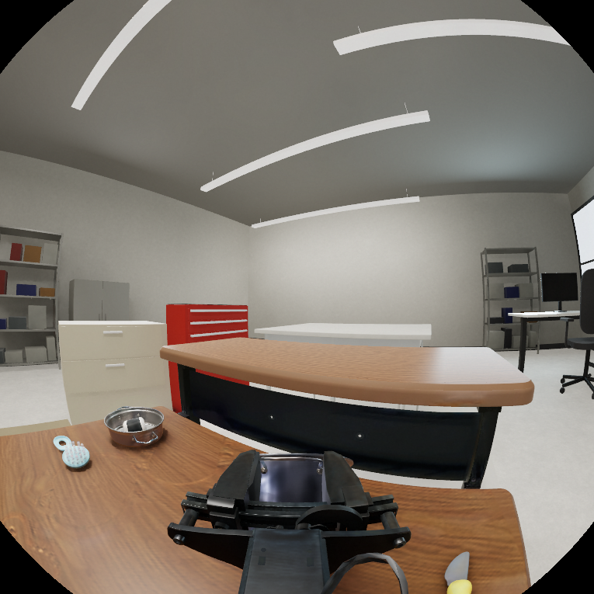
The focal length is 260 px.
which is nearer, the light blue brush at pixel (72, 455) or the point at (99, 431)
The light blue brush at pixel (72, 455) is the nearer one.
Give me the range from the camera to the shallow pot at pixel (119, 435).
The shallow pot at pixel (119, 435) sits about 26.6cm away.
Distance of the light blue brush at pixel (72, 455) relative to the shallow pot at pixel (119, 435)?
roughly 8.4cm
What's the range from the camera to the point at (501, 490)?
I'd say 15.8cm.
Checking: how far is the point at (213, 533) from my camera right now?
Looks like 6.6cm.
